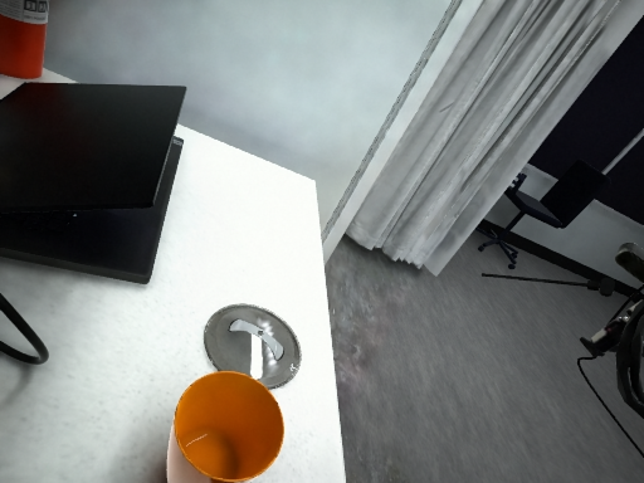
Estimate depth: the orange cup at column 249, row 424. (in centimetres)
About 30.9 centimeters.

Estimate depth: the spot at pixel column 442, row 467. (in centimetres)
About 152.5 centimeters.

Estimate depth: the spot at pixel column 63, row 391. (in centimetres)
About 30.5 centimeters.

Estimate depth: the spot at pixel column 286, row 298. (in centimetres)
About 51.1 centimeters.

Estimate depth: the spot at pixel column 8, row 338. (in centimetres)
About 31.6 centimeters.

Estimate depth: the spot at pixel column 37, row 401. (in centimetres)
About 29.1 centimeters.

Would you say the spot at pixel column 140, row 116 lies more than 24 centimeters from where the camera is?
Yes

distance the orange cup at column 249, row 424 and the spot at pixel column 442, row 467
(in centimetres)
I get 152.3 centimeters.

